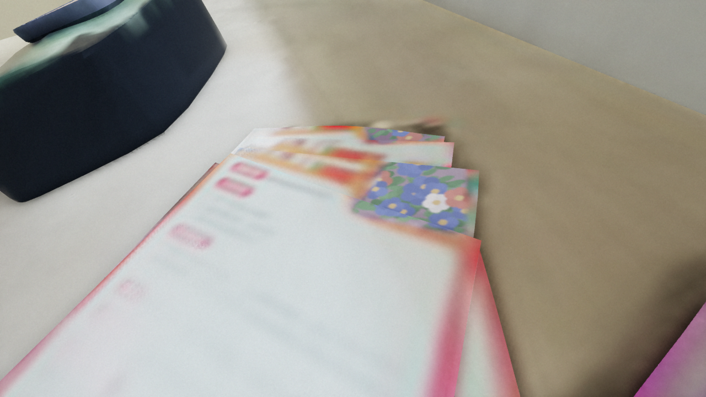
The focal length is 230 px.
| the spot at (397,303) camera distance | 79 millimeters |
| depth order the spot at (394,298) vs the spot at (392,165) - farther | the spot at (392,165) |
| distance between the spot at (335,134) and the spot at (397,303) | 104 millimeters |
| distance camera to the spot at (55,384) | 80 millimeters |
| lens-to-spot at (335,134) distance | 144 millimeters |
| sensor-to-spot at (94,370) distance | 81 millimeters |
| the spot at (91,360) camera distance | 83 millimeters |
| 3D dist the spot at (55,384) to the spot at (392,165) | 155 millimeters |
